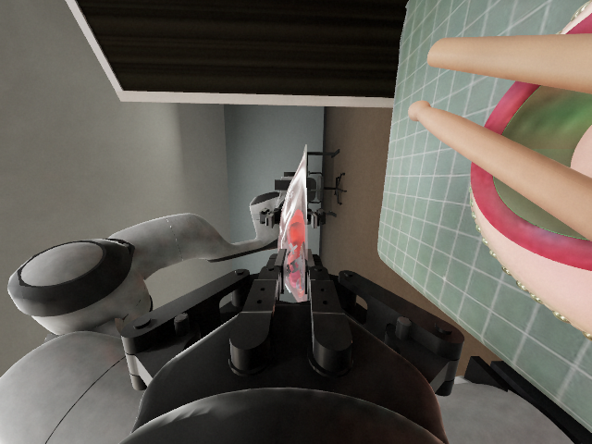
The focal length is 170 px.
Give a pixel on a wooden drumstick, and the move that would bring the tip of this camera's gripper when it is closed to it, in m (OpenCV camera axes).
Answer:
(535, 171), offset (0.104, -0.057, -0.077)

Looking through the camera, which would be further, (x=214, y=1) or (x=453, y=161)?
(x=214, y=1)

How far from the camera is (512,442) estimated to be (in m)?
0.184

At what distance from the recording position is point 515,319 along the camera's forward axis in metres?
0.227

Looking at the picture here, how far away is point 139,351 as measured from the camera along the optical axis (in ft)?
0.207

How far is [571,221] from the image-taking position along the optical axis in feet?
0.212

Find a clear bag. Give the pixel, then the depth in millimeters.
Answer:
(297, 234), 142 millimeters

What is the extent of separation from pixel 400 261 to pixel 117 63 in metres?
1.208

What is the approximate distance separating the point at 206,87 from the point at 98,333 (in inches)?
33.67

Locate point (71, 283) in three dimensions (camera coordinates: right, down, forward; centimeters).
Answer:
(-26.8, 7.4, 20.7)

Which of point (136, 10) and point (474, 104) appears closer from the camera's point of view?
point (474, 104)

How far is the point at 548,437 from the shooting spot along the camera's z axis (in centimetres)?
18.3

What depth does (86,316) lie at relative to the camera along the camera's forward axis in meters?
0.230

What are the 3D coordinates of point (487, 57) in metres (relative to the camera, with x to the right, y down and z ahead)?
(0.101, -0.086, 0.091)

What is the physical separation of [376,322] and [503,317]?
30.4 cm

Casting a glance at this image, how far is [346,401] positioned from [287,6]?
36.10 inches

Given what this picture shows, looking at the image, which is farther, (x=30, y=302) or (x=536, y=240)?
(x=30, y=302)

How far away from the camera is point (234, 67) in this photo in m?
0.673

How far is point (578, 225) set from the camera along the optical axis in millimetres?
63
